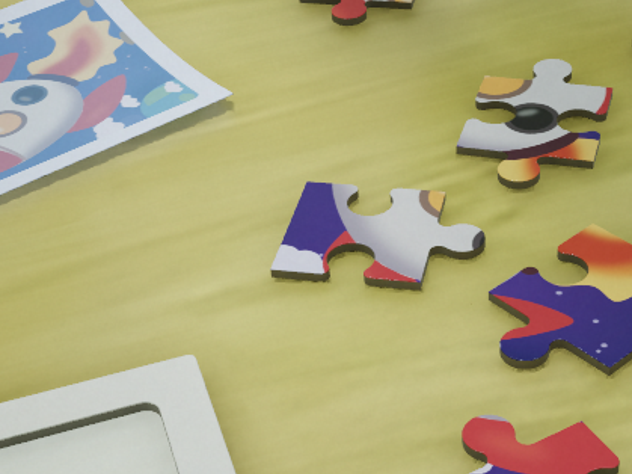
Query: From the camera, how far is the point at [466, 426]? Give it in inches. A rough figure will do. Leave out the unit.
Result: 9
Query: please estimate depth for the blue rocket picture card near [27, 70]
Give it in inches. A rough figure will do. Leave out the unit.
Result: 14
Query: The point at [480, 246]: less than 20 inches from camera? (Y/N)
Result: Y
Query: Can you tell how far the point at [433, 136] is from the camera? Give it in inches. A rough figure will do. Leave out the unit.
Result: 12
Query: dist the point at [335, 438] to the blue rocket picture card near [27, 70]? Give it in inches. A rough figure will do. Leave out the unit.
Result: 6
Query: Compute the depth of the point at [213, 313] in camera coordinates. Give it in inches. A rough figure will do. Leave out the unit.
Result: 11
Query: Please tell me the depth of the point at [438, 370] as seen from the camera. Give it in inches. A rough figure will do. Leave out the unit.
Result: 10
